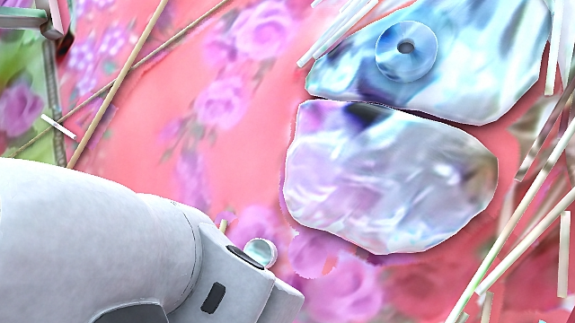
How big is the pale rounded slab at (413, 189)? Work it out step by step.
Real size ≈ 25.4 cm
Endpoints: (287, 152), (483, 210)
Size in the image = √((483 − 287)² + (210 − 152)²) = 204 px
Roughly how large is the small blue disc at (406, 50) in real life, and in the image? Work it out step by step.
Real size ≈ 8.1 cm
Endpoints: (406, 20), (406, 82)
Size in the image = 82 − 20 = 62 px
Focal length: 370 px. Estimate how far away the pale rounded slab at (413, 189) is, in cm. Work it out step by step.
Depth = focal length × real size ÷ size in the image = 370 × 25.4 ÷ 204 = 46.1 cm
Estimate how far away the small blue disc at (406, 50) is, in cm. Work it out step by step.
Depth = focal length × real size ÷ size in the image = 370 × 8.1 ÷ 62 = 48.3 cm
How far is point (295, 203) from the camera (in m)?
0.476
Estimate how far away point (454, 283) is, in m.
0.450
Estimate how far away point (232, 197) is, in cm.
53.2
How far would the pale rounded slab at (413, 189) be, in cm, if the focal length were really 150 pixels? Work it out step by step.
Depth = focal length × real size ÷ size in the image = 150 × 25.4 ÷ 204 = 18.7 cm
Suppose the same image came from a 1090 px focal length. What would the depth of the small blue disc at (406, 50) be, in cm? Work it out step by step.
Depth = focal length × real size ÷ size in the image = 1090 × 8.1 ÷ 62 = 142.4 cm
